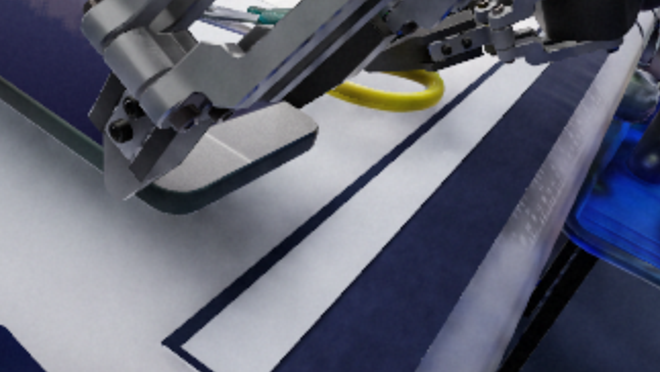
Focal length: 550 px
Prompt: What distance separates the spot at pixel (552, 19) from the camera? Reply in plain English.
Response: Somewhere near 248mm.

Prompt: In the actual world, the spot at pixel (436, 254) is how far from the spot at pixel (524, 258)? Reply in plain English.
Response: ~55mm

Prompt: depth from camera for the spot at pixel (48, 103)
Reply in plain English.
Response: 172mm, roughly.

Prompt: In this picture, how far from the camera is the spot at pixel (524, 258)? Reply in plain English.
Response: I'd say 243mm.

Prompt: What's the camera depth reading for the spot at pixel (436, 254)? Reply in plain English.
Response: Looks like 213mm.

